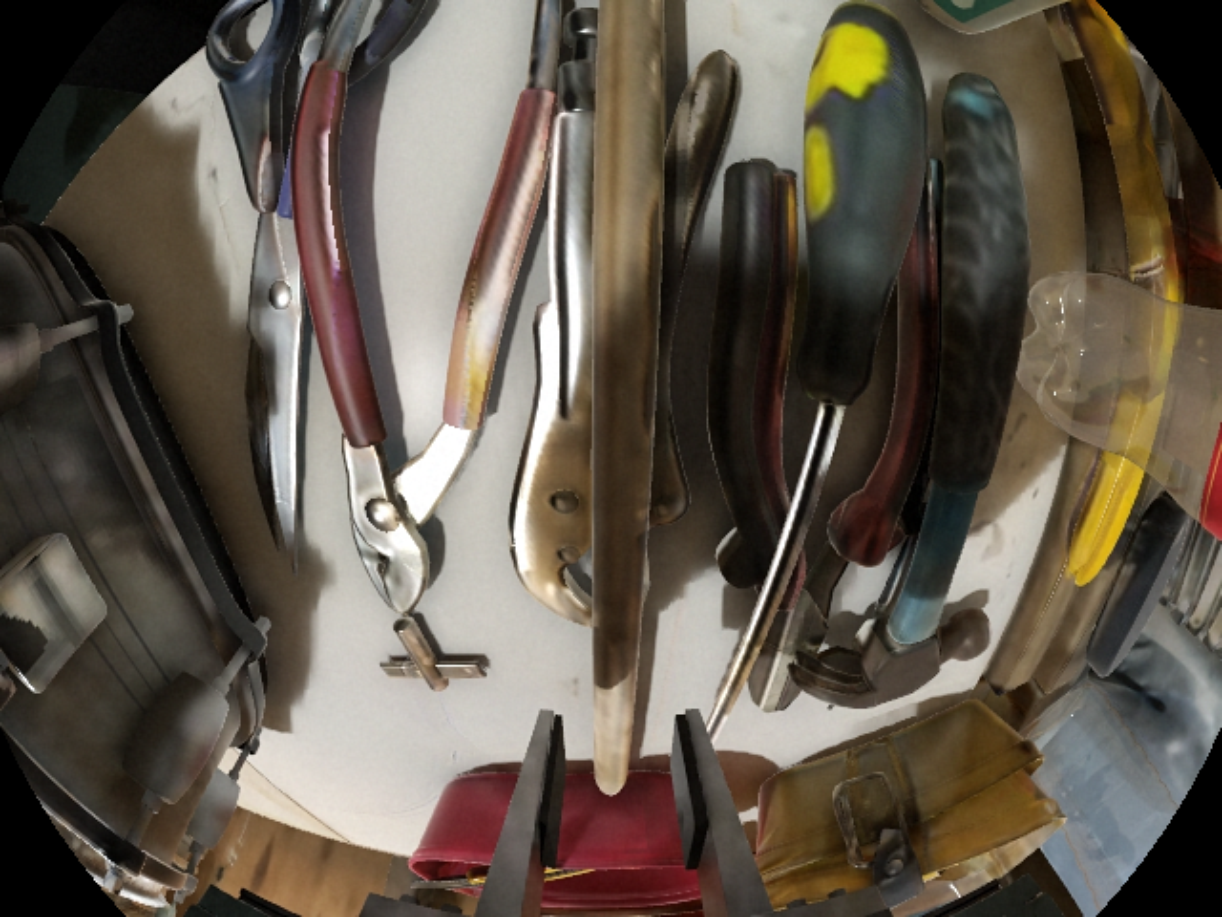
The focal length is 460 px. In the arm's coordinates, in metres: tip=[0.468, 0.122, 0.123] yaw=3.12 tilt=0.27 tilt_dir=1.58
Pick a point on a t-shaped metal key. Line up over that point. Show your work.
T-shaped metal key: at (426, 661)
Spot straight below the gripper: (618, 682)
Error right in the image ~ -0.075 m
Error up in the image ~ -0.015 m, after correcting for the viewing angle (in raw pixels, the point is above the landing spot)
Image right, in the arm's axes = (cos(yaw), sin(yaw)) = (cos(3.12), sin(3.12)) = (-1.000, 0.022)
Image up, in the arm's axes = (-sin(yaw), cos(yaw)) = (-0.022, -1.000)
Move = error right * image right + error up * image up = -0.075 * (-1.000, 0.022) + (-0.015) * (-0.022, -1.000) = (0.075, 0.013) m
New position = tip + move = (0.468, 0.122) + (0.075, 0.013) = (0.543, 0.135) m
Length of the move = sqrt(0.075**2 + 0.013**2) = 0.076 m
Lined up to begin with (within 0.02 m)? 0.076 >= 0.02, so no
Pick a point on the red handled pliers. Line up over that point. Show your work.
Red handled pliers: at (403, 497)
Spot straight below the gripper: (618, 682)
Error right in the image ~ -0.065 m
Error up in the image ~ 0.061 m
Image right, in the arm's axes = (cos(yaw), sin(yaw)) = (cos(3.12), sin(3.12)) = (-1.000, 0.022)
Image up, in the arm's axes = (-sin(yaw), cos(yaw)) = (-0.022, -1.000)
Move = error right * image right + error up * image up = -0.065 * (-1.000, 0.022) + 0.061 * (-0.022, -1.000) = (0.064, -0.062) m
New position = tip + move = (0.468, 0.122) + (0.064, -0.062) = (0.532, 0.060) m
Length of the move = sqrt(0.064**2 + (-0.062)**2) = 0.089 m
Lined up to begin with (within 0.02 m)? 0.089 >= 0.02, so no
